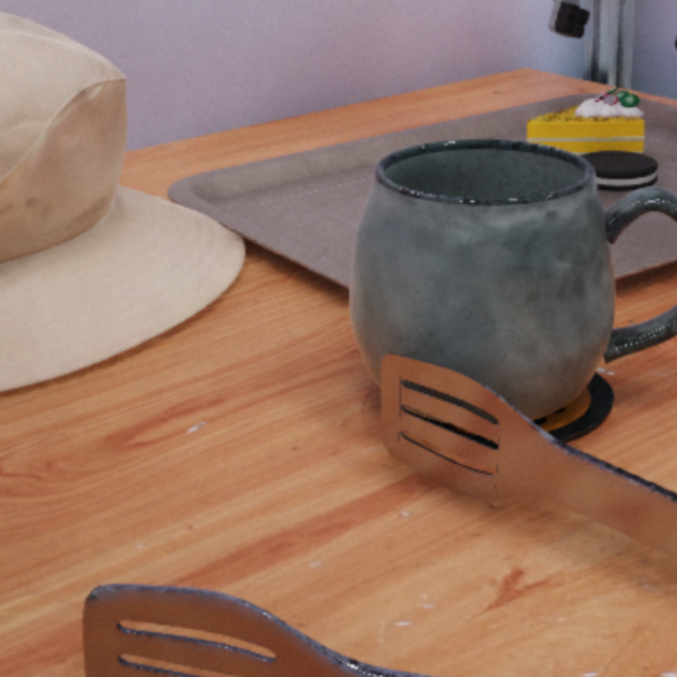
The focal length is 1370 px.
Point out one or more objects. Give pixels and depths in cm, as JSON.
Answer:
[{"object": "grey cup", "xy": [479, 219], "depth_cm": 45.7}]

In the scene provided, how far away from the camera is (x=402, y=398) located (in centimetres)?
46.4

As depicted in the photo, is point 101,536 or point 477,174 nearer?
point 101,536

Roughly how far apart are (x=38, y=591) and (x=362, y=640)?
100 mm

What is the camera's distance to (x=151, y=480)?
1.562 feet

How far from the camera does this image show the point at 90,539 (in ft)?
1.45

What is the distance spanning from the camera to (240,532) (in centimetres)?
44.4

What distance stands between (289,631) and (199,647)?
24mm

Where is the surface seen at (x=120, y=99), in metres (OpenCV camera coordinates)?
(-0.097, -0.107, 0.613)

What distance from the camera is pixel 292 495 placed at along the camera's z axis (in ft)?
1.52

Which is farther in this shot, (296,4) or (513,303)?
(296,4)

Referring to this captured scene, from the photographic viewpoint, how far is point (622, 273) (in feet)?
2.00

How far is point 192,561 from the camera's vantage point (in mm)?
429

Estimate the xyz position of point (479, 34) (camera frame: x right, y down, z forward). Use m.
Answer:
(0.105, -0.227, 1.014)

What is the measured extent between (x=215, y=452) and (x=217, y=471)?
0.01 m

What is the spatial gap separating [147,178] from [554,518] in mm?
431

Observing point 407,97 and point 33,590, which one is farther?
point 407,97

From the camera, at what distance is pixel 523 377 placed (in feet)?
1.55
